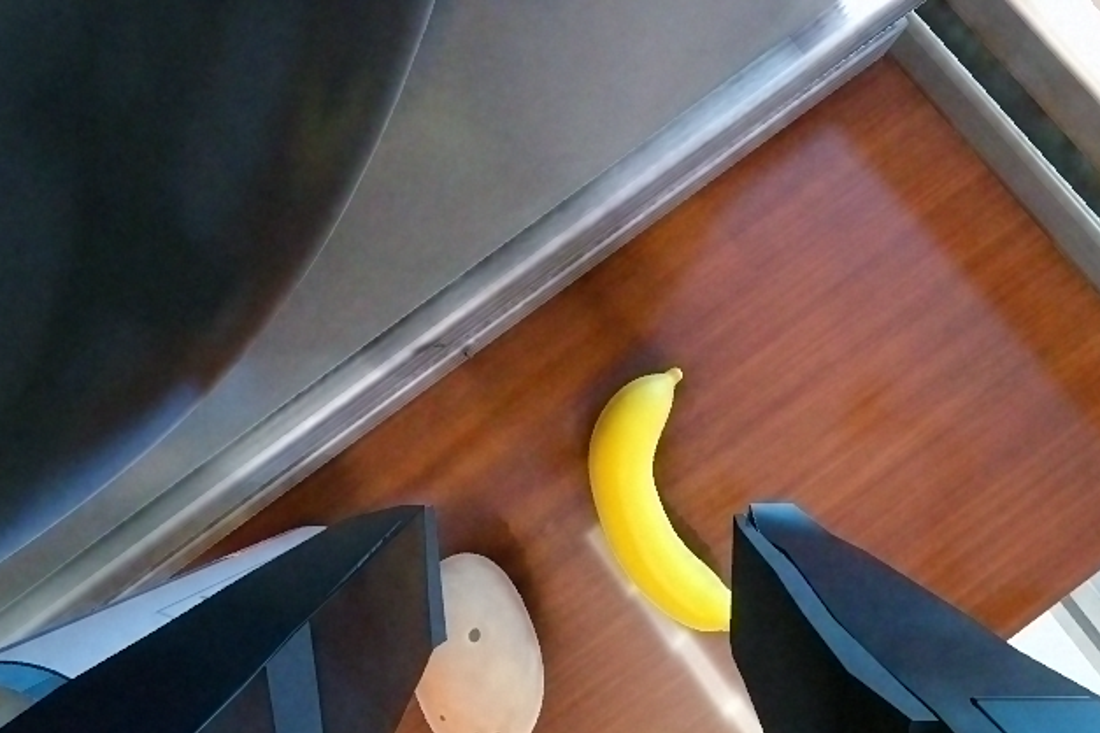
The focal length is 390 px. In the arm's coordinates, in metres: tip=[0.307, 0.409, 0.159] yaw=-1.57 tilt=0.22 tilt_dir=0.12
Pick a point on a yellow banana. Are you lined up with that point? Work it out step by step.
Yellow banana: pixel (634, 435)
Spot straight below the gripper: (595, 493)
Gap right in the image ≈ 0.012 m
Gap up in the image ≈ 0.019 m
Image right, in the arm's axes = (cos(yaw), sin(yaw)) = (cos(-1.57), sin(-1.57)) = (0.001, -1.000)
Image up, in the arm's axes = (-sin(yaw), cos(yaw)) = (1.000, 0.001)
Move = gap right × image right + gap up × image up = 0.012 × (0.001, -1.000) + 0.019 × (1.000, 0.001) = (0.019, -0.012) m
New position = tip + move = (0.307, 0.409) + (0.019, -0.012) = (0.326, 0.397) m
Length of the move = √(0.019² + (-0.012)²) = 0.022 m
Lined up (within 0.02 m)? 0.022 ≥ 0.02, so no
